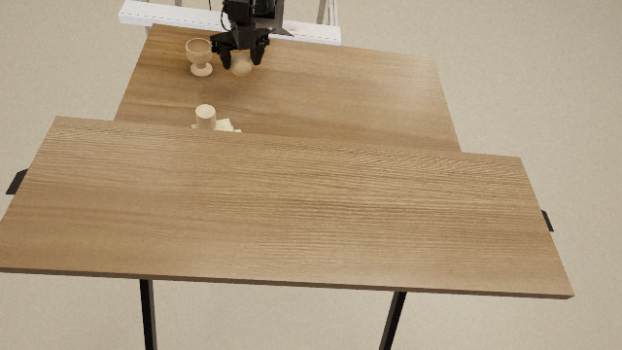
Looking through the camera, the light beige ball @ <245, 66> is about 67.1cm away.
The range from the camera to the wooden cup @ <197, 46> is 73.6cm.
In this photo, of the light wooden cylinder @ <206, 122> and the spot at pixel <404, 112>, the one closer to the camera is the light wooden cylinder @ <206, 122>.
